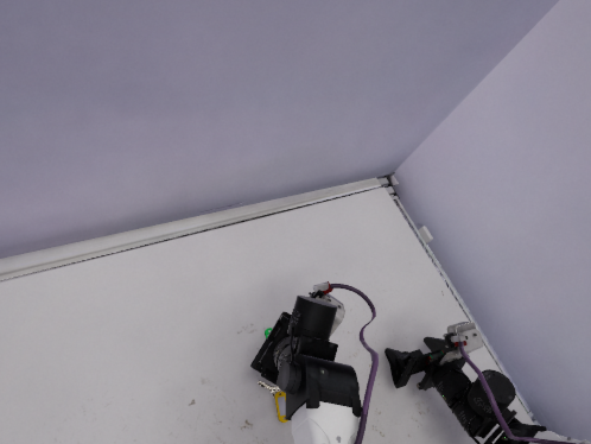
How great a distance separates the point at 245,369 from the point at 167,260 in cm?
23.9

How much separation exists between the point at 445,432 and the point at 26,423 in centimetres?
71.7

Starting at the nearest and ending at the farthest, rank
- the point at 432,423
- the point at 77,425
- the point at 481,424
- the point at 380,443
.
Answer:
the point at 77,425, the point at 481,424, the point at 380,443, the point at 432,423

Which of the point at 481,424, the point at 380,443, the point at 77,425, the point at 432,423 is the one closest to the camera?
the point at 77,425

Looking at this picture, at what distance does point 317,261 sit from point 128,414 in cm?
45.7

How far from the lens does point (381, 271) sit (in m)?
0.981

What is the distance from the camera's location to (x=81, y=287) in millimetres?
705

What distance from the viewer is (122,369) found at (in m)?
0.666

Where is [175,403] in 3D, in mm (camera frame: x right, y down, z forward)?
(-188, 284, 671)

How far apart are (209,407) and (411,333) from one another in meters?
0.457

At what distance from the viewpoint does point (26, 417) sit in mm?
588

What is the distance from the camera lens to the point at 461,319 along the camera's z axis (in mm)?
1002

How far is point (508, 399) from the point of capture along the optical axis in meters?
0.652

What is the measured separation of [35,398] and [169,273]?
0.272m

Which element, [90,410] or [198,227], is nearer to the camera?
[90,410]

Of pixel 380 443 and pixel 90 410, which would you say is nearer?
pixel 90 410

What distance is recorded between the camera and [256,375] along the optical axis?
0.745 metres

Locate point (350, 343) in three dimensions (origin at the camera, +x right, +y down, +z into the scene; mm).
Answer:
(109, 241, 852)

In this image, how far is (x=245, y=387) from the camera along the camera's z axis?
726 millimetres

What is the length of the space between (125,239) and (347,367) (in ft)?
1.597

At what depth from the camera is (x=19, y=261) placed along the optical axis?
0.700m

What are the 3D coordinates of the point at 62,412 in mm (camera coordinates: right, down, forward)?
(-330, 271, 607)

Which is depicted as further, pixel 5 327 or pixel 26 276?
pixel 26 276
